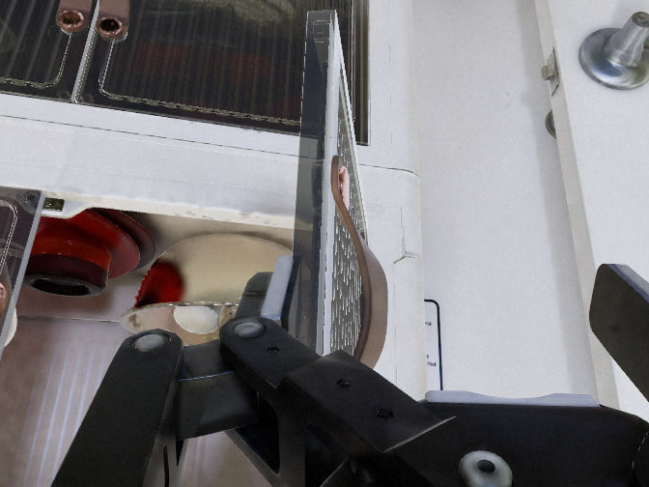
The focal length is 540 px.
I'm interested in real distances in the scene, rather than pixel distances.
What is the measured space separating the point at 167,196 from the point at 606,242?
0.46 meters

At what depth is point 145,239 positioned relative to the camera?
45.4 centimetres

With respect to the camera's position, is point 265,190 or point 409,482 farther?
point 265,190

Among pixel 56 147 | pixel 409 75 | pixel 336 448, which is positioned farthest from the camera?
pixel 409 75

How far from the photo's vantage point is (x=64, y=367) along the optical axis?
1.796 feet

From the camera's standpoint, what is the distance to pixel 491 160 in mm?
758

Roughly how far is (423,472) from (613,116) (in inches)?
26.18

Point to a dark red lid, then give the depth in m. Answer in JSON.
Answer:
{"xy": [83, 281], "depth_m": 0.435}

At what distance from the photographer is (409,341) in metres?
0.33

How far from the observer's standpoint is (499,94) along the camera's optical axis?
2.620ft

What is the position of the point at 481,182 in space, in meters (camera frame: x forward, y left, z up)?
(0.746, -0.222, 0.087)

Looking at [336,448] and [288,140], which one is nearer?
[336,448]

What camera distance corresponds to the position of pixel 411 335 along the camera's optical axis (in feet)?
1.09

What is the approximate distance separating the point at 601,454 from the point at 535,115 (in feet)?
2.57

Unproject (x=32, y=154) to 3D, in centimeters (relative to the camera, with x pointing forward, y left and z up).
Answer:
(32.5, 17.3, 5.4)

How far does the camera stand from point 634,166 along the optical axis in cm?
59.3

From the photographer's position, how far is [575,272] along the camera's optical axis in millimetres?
695

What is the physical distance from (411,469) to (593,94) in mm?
675
